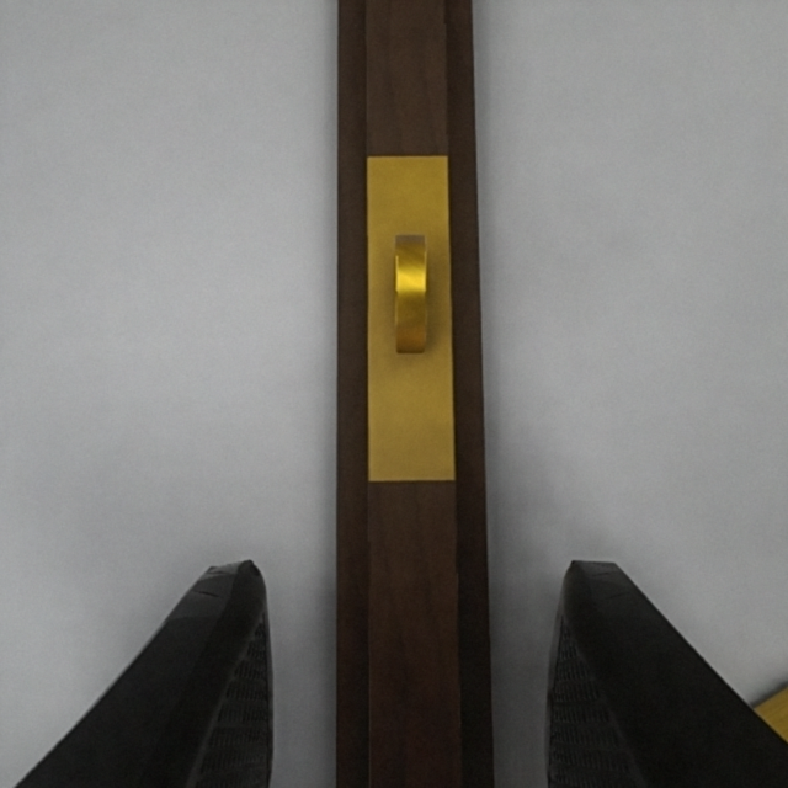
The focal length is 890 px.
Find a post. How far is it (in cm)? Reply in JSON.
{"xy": [402, 48], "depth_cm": 13.5}
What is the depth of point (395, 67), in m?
0.14
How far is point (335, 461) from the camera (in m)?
0.14
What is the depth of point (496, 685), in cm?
13.1
